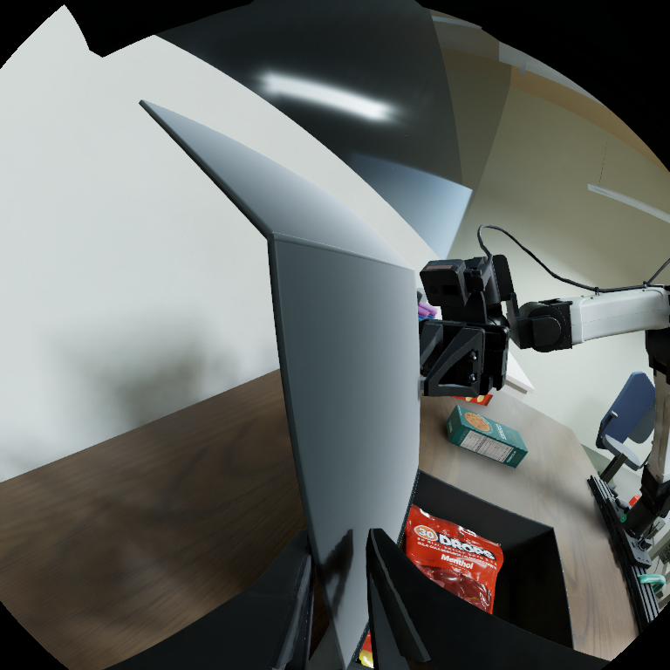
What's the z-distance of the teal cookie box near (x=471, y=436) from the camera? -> About 0.458 m.
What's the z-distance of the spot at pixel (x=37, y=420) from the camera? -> About 0.191 m.
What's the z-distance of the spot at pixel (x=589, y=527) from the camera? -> About 0.309 m.
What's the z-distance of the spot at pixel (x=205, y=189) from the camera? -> About 0.284 m.
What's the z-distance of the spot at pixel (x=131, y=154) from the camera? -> About 0.187 m.
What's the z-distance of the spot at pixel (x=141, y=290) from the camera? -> About 0.273 m.
